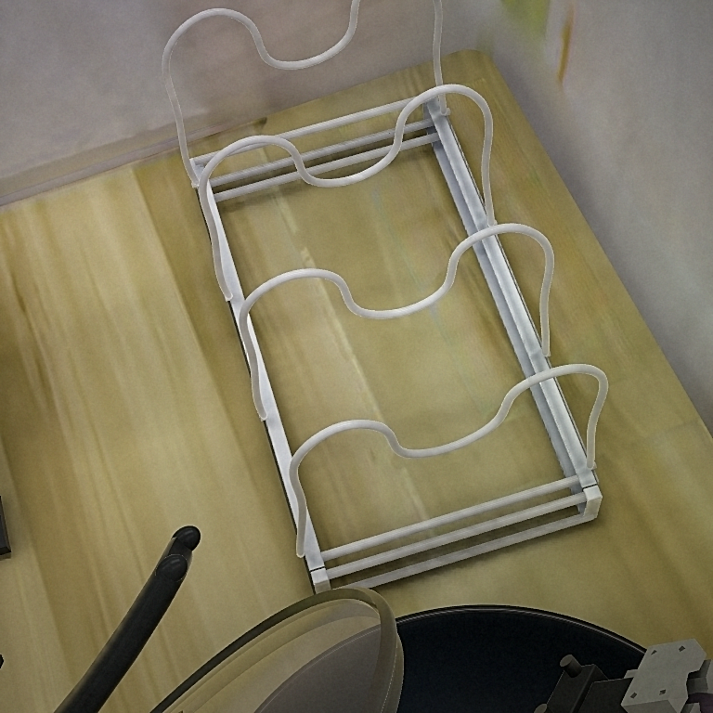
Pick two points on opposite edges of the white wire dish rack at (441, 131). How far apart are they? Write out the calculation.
Real size ≈ 16.2 cm
Edges: (232, 315), (531, 228)
Apparent size = √((531 - 232)² + (315 - 228)²) = 311 px
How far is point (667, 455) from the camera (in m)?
0.845
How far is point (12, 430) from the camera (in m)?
0.878
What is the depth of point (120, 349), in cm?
90.1
